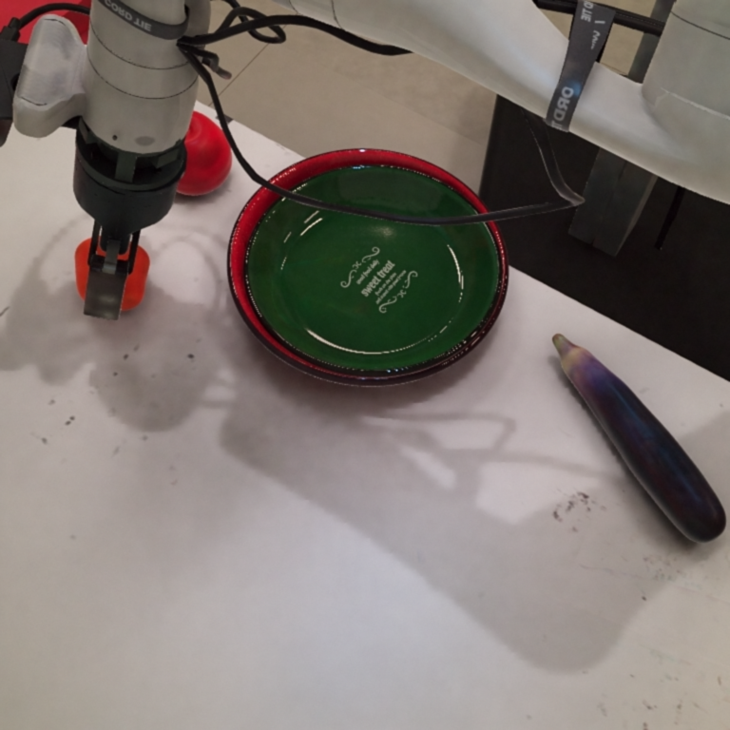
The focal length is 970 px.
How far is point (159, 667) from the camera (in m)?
0.709
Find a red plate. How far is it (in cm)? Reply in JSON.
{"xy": [250, 221], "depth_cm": 86.4}
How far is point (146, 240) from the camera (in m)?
0.890
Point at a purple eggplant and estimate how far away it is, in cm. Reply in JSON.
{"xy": [707, 517], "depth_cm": 73.7}
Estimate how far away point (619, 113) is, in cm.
42.1
